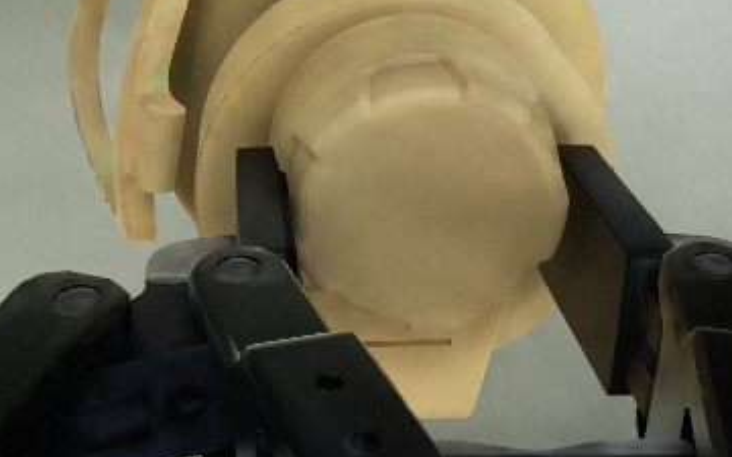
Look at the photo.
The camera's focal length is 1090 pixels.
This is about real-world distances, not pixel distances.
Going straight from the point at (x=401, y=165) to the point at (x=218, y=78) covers 1.9 in.
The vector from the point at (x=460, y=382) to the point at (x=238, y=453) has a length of 3.2 in.
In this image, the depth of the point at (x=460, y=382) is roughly 7.4 in.
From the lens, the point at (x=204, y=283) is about 4.8 in away.
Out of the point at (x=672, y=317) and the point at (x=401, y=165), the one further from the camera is the point at (x=401, y=165).
